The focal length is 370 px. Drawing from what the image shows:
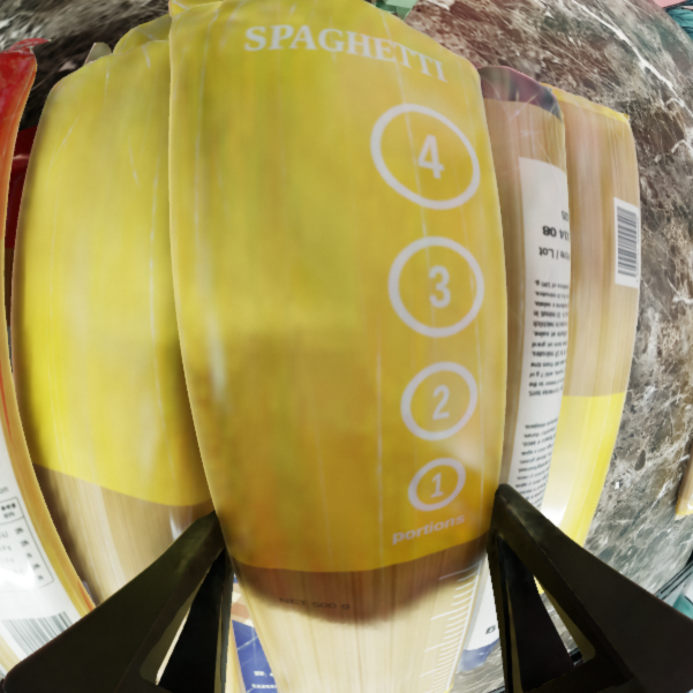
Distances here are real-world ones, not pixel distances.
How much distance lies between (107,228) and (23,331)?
4.2 centimetres

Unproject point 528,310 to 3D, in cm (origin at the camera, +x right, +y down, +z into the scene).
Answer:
(5.3, -1.1, 9.8)

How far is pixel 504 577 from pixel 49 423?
0.440ft

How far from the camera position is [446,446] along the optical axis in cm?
7.9

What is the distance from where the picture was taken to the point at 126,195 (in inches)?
2.80

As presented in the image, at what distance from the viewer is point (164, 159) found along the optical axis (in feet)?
0.231

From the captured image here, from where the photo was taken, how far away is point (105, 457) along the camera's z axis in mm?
79

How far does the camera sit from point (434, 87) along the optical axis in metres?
0.069

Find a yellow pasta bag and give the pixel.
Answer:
(317, 328)

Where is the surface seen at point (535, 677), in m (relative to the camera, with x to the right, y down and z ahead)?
(0.049, 0.085, 0.058)

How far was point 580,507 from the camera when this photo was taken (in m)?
0.135

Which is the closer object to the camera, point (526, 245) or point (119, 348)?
point (119, 348)

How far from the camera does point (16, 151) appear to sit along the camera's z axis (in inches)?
3.06

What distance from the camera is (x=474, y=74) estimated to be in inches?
3.08

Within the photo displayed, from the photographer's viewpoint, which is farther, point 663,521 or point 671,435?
point 663,521

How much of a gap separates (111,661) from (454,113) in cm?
12.8

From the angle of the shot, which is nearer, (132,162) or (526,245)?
(132,162)

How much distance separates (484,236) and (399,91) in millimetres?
38
